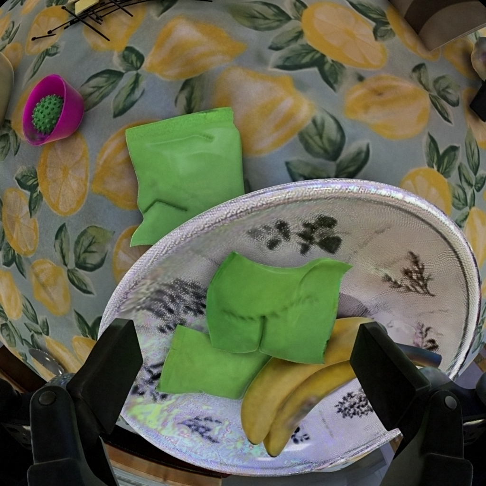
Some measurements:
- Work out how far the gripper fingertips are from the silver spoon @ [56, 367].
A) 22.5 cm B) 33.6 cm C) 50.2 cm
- B) 33.6 cm
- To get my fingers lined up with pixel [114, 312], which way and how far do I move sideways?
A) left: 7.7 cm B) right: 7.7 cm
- A) left: 7.7 cm
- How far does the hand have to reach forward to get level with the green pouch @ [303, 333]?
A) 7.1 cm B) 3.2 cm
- B) 3.2 cm
